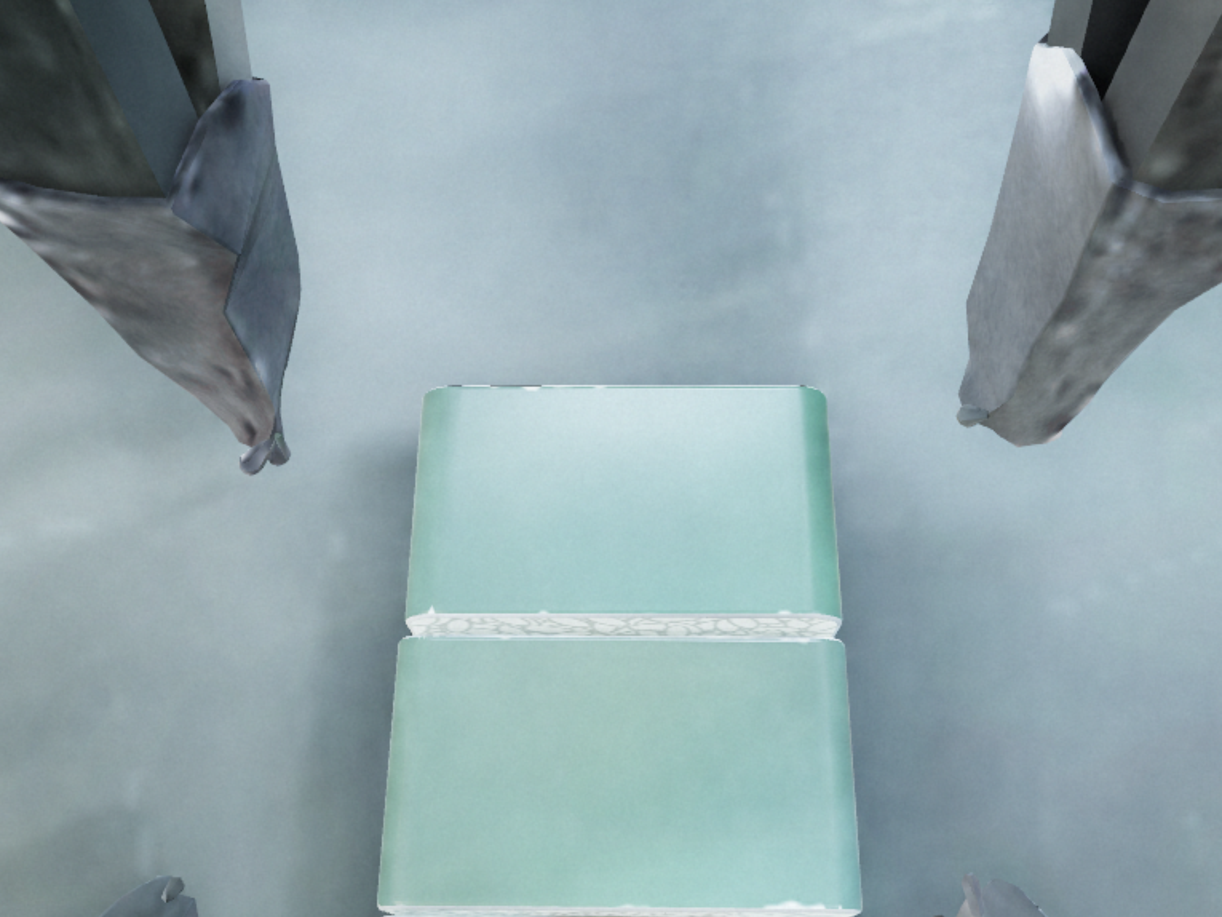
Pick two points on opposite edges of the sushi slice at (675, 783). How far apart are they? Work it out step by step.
Actual span ~ 3.7 cm
Edge pixels: (386, 782), (854, 785)
Span in pixels = sqrt((854 - 386)**2 + (785 - 782)**2) = 468 px
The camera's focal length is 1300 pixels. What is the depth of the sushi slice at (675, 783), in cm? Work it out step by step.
Distance = focal length * actual span / span in pixels = 1300 * 3.7 / 468 = 10.3 cm
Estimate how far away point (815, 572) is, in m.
0.11
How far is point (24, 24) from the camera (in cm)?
7.5
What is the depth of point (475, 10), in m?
0.18
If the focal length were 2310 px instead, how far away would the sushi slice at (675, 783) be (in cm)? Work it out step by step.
Distance = focal length * actual span / span in pixels = 2310 * 3.7 / 468 = 18.3 cm
